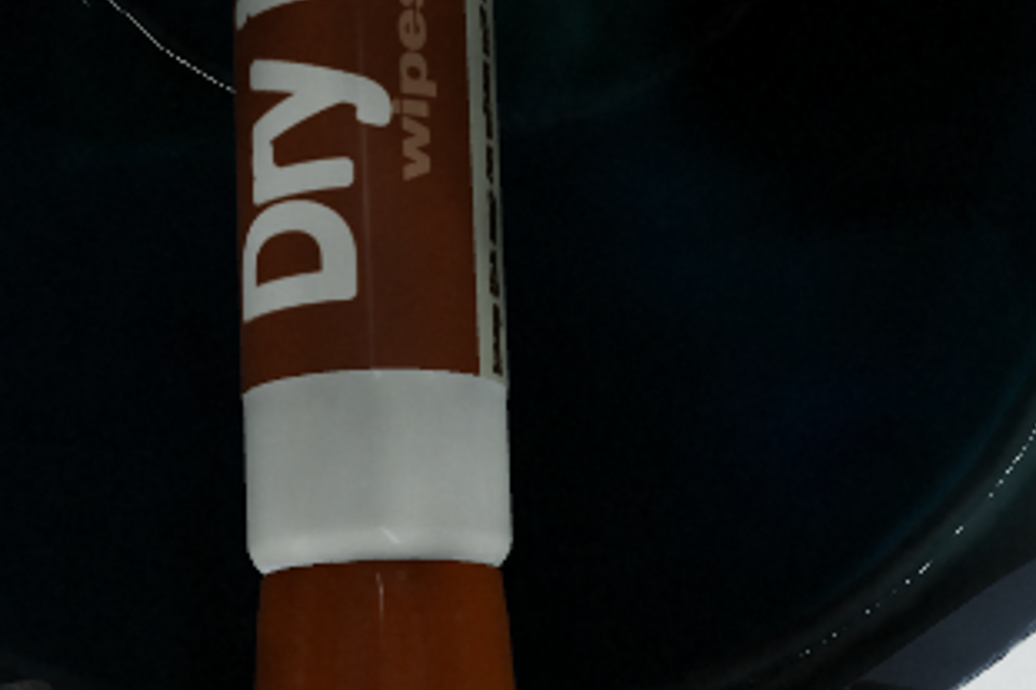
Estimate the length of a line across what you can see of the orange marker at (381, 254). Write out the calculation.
Physical span: about 1.7 cm
Edges: (236, 258), (502, 252)
Span in pixels = sqrt((502 - 236)^2 + (258 - 252)^2) = 266 px
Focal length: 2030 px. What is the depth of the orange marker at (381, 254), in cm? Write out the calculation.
Depth = focal length * physical span / span in pixels = 2030 * 1.7 / 266 = 13.0 cm
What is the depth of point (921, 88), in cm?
14.6
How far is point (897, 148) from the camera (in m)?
0.147
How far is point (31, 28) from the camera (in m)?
0.177
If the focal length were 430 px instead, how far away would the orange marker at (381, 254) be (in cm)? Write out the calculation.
Depth = focal length * physical span / span in pixels = 430 * 1.7 / 266 = 2.7 cm
